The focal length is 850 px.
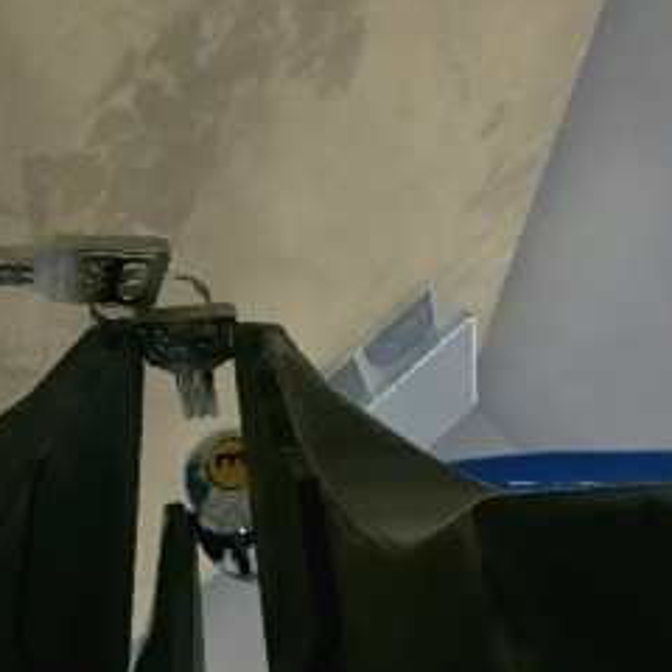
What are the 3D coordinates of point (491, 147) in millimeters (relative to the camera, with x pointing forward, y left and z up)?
(481, -85, 107)

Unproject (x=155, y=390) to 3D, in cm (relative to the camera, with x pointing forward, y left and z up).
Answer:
(41.2, 8.9, -2.5)

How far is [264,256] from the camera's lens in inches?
15.34

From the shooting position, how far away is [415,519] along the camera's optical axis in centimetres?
6.8

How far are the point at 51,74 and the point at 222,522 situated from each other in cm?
12.8

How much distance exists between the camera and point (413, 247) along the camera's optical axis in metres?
0.510

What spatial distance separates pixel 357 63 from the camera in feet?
1.069

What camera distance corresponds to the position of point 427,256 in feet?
1.762

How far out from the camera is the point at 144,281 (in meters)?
0.128

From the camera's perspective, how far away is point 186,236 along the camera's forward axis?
33.2 cm

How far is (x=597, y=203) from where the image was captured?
56.2cm

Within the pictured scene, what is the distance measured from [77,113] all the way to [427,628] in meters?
0.223
